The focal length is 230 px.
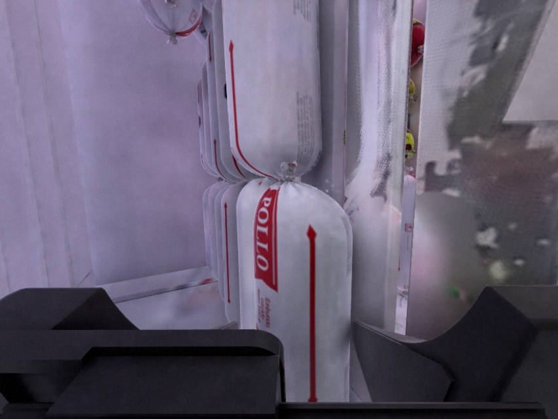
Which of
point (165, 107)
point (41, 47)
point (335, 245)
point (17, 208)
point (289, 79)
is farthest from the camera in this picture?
point (165, 107)

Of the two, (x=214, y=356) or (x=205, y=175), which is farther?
(x=205, y=175)

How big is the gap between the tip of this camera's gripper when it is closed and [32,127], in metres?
0.330

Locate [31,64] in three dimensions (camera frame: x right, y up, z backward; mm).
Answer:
(-264, 157, -263)

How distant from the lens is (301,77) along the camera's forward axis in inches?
5.87

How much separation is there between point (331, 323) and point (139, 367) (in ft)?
0.359

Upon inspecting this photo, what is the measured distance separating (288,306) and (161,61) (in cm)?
50.5

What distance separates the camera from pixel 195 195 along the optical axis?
0.488 m

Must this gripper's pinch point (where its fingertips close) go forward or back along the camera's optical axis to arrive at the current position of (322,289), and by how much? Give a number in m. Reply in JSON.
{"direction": "back", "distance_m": 0.027}

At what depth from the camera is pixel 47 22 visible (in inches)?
12.07

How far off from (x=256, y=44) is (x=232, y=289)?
0.729 feet

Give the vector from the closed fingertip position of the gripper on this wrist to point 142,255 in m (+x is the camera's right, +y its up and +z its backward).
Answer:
(-0.274, -0.013, -0.316)

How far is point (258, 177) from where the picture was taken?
0.754 feet

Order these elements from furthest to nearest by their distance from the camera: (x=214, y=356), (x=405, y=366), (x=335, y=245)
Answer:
1. (x=335, y=245)
2. (x=405, y=366)
3. (x=214, y=356)

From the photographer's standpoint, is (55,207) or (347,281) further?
(55,207)

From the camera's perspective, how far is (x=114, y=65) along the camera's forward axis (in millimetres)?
412

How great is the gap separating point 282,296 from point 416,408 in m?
0.095

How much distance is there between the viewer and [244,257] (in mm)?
196

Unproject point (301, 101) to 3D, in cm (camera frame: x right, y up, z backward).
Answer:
(1.6, 7.2, -15.0)

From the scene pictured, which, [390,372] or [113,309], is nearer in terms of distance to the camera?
[113,309]

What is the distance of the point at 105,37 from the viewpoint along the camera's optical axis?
403mm

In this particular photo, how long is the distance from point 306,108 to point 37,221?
0.986 feet

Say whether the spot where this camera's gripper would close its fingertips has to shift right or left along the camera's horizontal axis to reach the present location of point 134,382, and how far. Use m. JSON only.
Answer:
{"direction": "left", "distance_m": 0.031}

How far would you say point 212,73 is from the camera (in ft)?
0.872

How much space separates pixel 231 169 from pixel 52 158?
0.814ft

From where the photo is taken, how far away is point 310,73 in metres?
0.154

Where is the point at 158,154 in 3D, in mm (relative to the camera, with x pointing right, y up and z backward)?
(-228, 106, -453)
